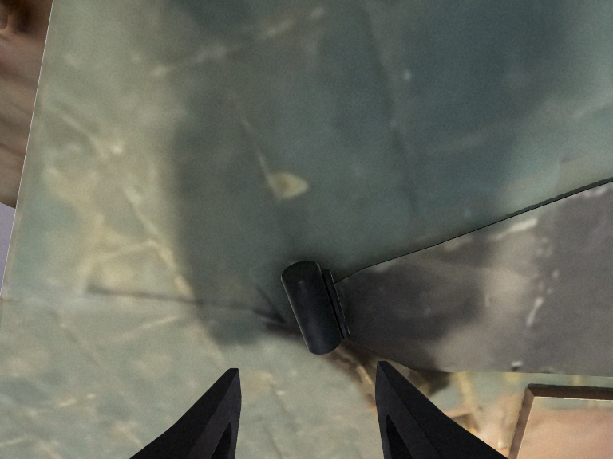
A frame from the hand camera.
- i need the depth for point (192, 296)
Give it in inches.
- Somewhere near 5.3 inches.
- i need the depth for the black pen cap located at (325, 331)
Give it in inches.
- Somewhere near 4.9 inches.
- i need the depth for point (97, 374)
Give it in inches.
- Somewhere near 5.8 inches.
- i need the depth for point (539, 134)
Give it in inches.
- Somewhere near 4.4 inches.
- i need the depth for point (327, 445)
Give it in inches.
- Somewhere near 6.5 inches.
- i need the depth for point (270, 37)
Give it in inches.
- Somewhere near 4.0 inches.
